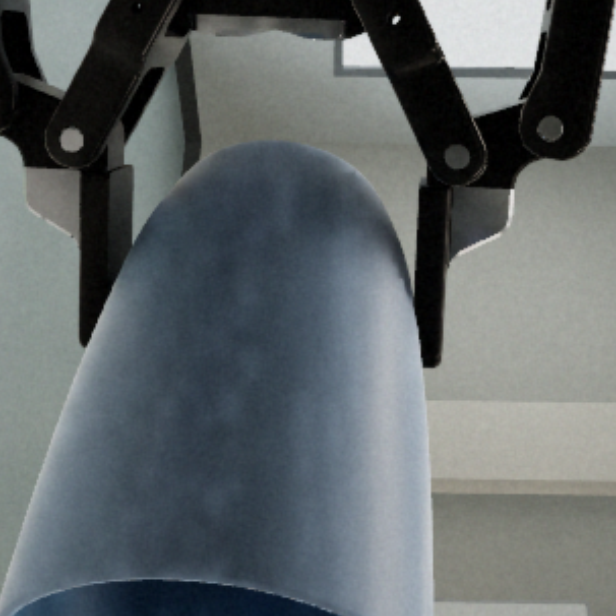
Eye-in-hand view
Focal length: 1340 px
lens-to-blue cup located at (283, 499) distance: 21.4 centimeters
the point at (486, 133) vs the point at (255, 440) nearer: the point at (255, 440)
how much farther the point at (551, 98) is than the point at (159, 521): 4.9 centimeters
